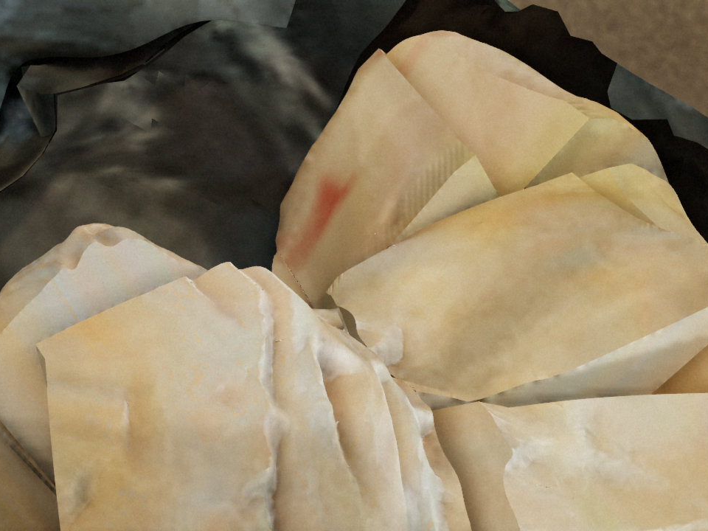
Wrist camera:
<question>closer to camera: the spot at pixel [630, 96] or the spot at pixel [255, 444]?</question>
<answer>spot at pixel [255, 444]</answer>
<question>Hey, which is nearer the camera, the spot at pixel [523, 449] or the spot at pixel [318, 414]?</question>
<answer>spot at pixel [318, 414]</answer>
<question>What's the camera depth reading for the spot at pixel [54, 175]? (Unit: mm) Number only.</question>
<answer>321</answer>
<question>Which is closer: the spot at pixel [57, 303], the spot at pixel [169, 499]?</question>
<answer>spot at pixel [169, 499]</answer>
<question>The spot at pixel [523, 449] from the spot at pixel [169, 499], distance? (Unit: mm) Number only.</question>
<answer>77</answer>
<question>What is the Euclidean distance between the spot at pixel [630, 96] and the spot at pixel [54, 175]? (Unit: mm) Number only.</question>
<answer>304</answer>
